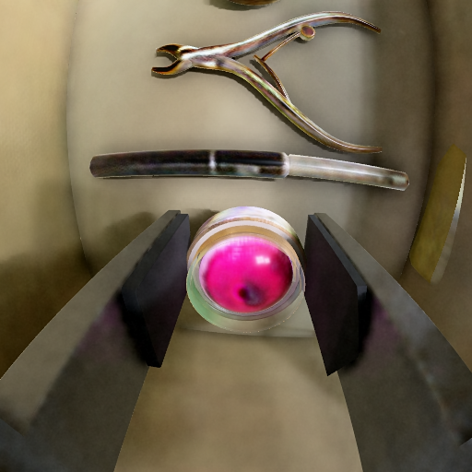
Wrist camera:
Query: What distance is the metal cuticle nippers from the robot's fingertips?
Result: 3.0 inches
